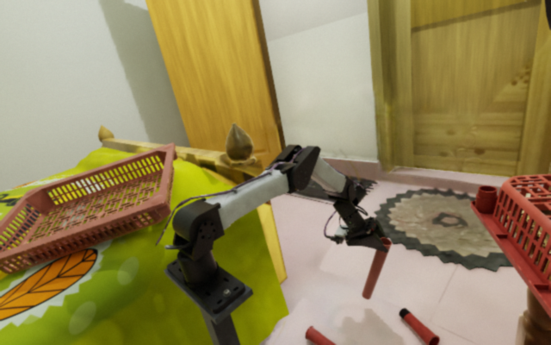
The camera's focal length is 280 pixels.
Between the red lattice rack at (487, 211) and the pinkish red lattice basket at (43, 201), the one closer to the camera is the red lattice rack.
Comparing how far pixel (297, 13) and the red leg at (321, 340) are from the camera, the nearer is the red leg at (321, 340).
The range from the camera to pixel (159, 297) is 0.716 m.
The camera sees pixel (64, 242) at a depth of 0.724 m.
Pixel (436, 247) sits 1.232 m from the camera.
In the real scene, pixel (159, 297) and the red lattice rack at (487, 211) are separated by 0.777 m, point to point.
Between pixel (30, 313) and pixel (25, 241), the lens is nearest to pixel (30, 313).
